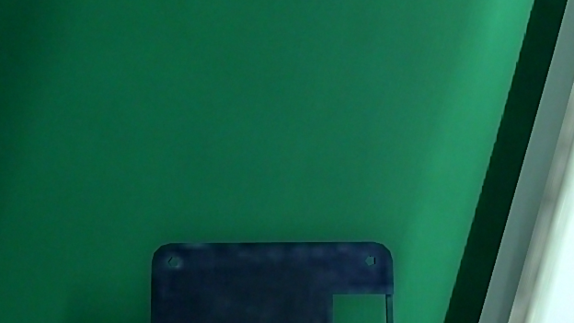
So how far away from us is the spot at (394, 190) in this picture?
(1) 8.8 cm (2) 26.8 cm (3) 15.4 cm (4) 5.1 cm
3
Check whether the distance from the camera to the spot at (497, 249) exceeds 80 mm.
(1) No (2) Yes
2
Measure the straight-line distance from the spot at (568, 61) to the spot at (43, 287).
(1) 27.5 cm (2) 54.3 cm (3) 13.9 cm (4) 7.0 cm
3
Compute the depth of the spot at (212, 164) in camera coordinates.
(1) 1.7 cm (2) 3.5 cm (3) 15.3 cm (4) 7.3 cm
3
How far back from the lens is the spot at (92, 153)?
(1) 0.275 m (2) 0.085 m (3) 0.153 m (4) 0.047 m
3
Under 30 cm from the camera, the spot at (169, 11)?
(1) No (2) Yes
2
